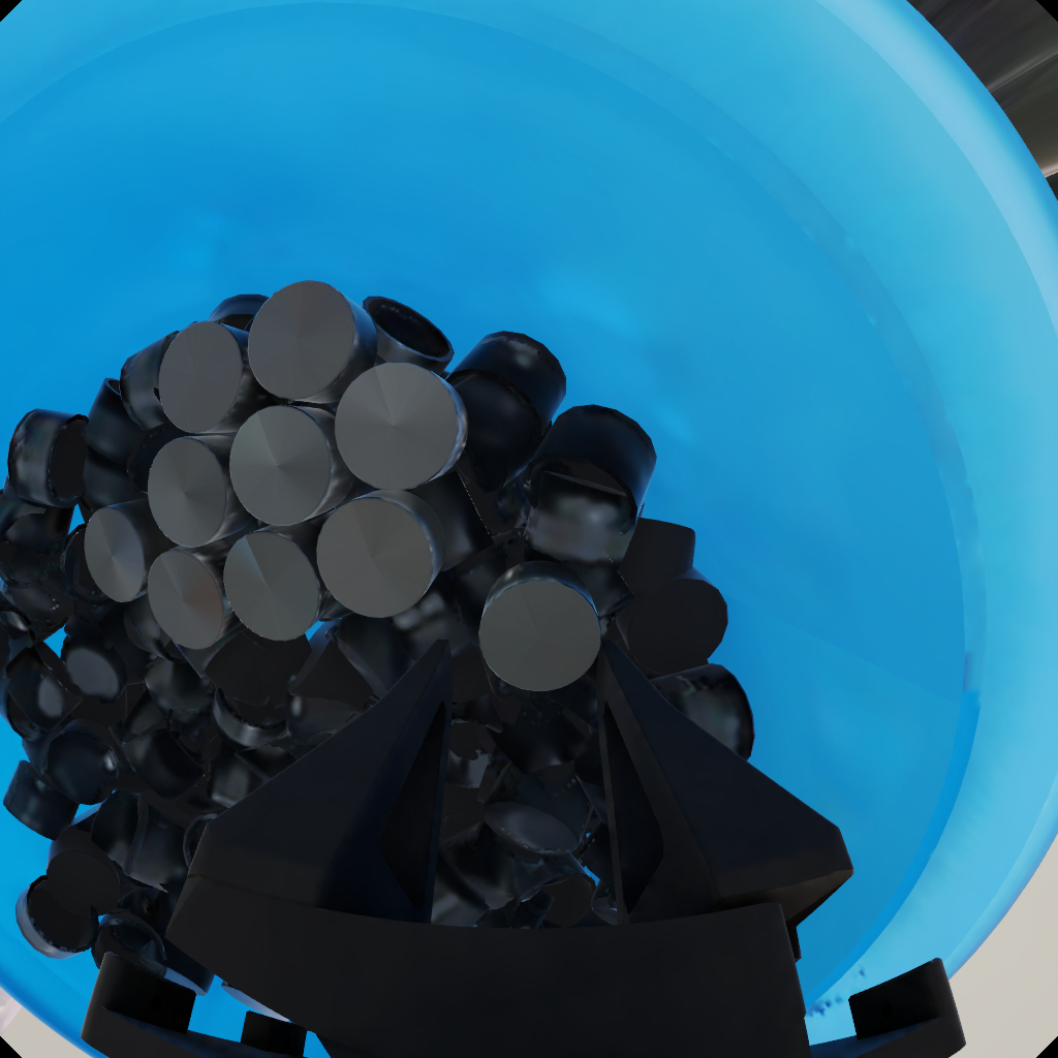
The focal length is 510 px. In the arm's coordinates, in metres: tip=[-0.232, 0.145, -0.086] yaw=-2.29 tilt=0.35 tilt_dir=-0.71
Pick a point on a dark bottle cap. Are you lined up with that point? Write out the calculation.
Dark bottle cap: pixel (292, 343)
Where the gripper would land: (525, 643)
Error right in the image ~ -0.052 m
Error up in the image ~ 0.076 m
Image right, in the arm's axes = (cos(yaw), sin(yaw)) = (cos(-2.29), sin(-2.29)) = (-0.659, -0.752)
Image up, in the arm's axes = (-sin(yaw), cos(yaw)) = (0.752, -0.659)
Move = error right * image right + error up * image up = -0.052 * (-0.659, -0.752) + 0.076 * (0.752, -0.659) = (0.091, -0.011) m
New position = tip + move = (-0.232, 0.145) + (0.091, -0.011) = (-0.141, 0.134) m
Distance to move = sqrt(0.091**2 + (-0.011)**2) = 0.092 m
Lined up (within 0.02 m)? 0.092 >= 0.02, so no
